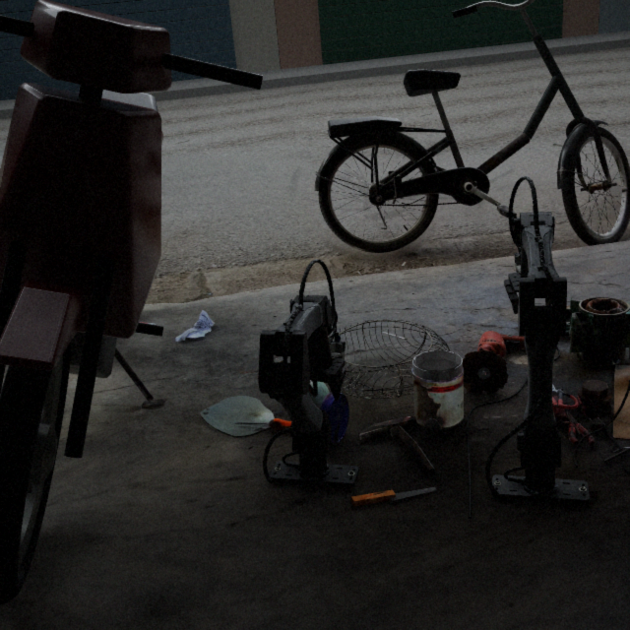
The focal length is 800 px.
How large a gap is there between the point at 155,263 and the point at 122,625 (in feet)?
2.498

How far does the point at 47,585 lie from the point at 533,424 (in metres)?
1.032

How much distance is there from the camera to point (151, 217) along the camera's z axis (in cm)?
167.5

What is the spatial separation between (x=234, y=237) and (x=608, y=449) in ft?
7.376

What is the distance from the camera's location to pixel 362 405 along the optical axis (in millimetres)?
2129

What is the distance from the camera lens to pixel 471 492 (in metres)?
1.728

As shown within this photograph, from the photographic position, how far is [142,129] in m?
1.578

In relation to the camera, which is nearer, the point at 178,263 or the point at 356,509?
the point at 356,509

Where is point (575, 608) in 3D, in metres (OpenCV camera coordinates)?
(0.459, 0.518, 1.403)

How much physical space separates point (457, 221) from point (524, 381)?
162.7cm

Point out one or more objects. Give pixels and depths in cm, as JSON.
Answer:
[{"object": "crumpled printed paper", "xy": [199, 332], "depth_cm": 264.0}, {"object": "hammer", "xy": [407, 441], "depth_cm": 190.7}, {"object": "rusty weight", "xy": [599, 399], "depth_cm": 196.1}, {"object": "white tub", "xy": [444, 367], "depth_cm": 203.8}, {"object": "grey plate", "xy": [218, 413], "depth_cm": 214.1}]

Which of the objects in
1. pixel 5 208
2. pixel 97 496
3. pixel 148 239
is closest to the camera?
pixel 5 208

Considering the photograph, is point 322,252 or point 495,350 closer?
point 495,350

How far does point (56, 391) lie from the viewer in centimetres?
170.0

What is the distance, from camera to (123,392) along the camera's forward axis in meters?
2.316

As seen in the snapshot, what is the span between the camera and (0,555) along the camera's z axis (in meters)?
1.294

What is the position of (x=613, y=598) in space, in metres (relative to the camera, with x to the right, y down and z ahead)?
(0.532, 0.505, 1.417)

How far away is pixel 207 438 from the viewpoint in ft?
6.687
